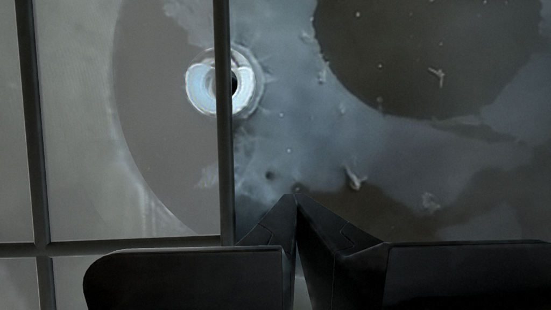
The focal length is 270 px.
Question: The spot at x=341, y=224 is how far from the camera?
Answer: Roughly 0.076 m.

Question: How far does the spot at x=197, y=238 sit from the spot at x=36, y=143?
Answer: Roughly 0.067 m.

Question: Let me know the depth of the spot at x=229, y=71.
Answer: Roughly 0.096 m.

